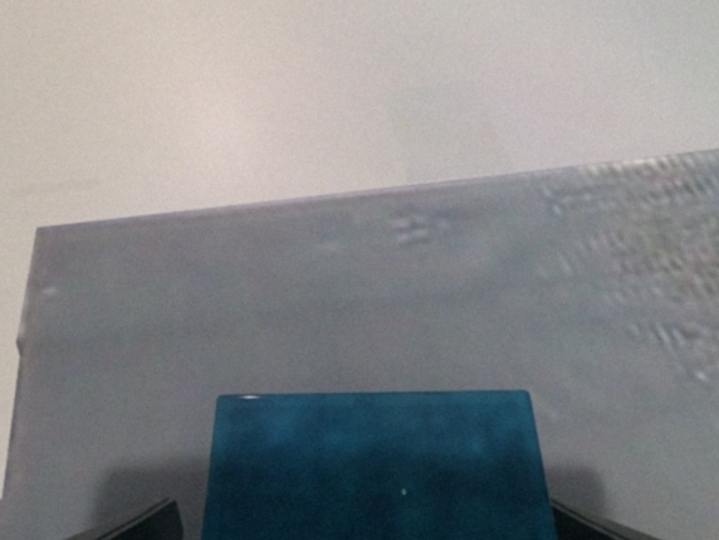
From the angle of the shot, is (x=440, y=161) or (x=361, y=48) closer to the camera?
(x=440, y=161)

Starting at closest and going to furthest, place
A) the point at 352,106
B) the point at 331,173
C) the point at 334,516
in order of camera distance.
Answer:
the point at 334,516 → the point at 331,173 → the point at 352,106

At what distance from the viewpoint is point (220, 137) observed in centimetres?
22.8

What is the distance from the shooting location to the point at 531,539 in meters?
0.092

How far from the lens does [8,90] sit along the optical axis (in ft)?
0.803

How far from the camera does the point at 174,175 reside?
0.217m

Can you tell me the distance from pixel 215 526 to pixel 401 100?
18.9 centimetres

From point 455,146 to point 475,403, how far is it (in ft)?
0.461

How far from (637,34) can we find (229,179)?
19.1 cm

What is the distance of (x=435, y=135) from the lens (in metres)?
0.229

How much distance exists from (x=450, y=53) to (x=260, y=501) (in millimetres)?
216

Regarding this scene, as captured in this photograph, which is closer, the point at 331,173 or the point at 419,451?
the point at 419,451

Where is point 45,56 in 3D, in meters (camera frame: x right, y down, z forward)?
(-0.138, -0.094, 0.257)

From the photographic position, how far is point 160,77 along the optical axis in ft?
0.817

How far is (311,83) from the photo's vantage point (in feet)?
0.808

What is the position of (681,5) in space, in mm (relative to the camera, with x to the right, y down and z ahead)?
(148, -121, 276)

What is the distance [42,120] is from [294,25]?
116 mm

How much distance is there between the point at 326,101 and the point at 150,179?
3.02 inches

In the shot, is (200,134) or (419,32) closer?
(200,134)

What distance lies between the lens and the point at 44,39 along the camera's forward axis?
26.4 centimetres

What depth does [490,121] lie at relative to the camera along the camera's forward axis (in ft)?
0.765

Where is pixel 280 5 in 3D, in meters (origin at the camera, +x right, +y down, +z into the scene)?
(-0.037, -0.123, 0.278)

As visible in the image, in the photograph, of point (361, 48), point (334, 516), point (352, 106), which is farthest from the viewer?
point (361, 48)
